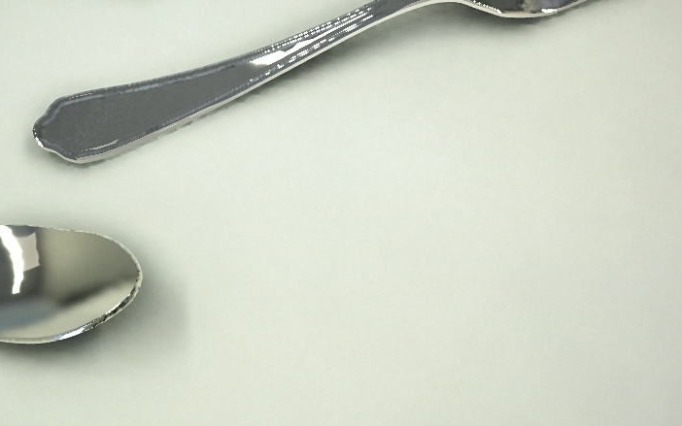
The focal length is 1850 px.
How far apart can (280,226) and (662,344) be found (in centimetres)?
9.9

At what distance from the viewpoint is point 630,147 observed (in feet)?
1.525

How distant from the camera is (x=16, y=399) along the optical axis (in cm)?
44.4

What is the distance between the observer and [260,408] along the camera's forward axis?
1.430 feet

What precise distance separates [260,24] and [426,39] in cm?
4.5

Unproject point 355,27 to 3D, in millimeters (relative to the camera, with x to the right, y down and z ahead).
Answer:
(4, -48, 481)

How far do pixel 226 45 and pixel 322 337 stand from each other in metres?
0.094

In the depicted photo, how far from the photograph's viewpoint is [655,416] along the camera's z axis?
16.72 inches

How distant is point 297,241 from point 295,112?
4.0 centimetres

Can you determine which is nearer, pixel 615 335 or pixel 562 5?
pixel 615 335

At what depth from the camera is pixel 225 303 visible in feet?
1.484

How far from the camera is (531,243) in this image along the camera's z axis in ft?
1.486

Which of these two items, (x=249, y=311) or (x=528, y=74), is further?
(x=528, y=74)

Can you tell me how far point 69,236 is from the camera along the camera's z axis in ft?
1.499

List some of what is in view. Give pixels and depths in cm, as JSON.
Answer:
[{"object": "spoon", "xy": [24, 301], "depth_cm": 45.5}]

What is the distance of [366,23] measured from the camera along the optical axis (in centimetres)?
48.0

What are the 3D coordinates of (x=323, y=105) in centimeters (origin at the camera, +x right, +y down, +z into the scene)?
(-0.4, -2.8, 48.1)
